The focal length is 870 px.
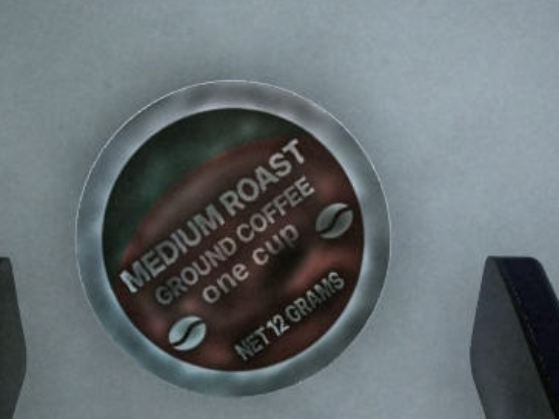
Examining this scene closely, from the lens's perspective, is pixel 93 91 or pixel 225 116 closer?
pixel 225 116

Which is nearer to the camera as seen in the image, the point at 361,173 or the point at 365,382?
the point at 361,173

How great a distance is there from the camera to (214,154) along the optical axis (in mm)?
136

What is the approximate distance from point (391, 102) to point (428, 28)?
0.02m

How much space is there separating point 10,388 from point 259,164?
5.0 centimetres

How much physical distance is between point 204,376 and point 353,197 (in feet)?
0.12

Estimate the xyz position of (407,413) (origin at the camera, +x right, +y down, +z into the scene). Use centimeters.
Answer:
(2.7, 4.4, 18.7)

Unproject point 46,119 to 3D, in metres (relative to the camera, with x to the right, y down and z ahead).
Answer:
(-0.048, -0.019, 0.180)

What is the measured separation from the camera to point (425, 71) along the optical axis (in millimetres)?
181

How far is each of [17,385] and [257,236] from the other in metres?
0.04

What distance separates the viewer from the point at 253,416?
0.611 feet

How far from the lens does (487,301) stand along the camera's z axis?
0.13 metres

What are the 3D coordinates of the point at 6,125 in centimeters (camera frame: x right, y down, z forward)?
(-5.7, -1.7, 18.0)

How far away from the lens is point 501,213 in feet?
0.60

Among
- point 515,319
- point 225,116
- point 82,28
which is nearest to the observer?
point 515,319

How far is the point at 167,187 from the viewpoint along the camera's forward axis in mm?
136

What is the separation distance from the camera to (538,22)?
0.593ft

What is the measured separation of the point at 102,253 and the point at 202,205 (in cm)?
1.8

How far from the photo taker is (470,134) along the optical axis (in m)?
0.18

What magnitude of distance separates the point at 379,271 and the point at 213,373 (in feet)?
0.10

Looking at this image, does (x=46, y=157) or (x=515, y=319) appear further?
(x=46, y=157)

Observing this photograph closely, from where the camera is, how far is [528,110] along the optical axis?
18.2cm

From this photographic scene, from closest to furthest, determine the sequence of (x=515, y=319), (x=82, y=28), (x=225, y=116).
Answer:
(x=515, y=319)
(x=225, y=116)
(x=82, y=28)
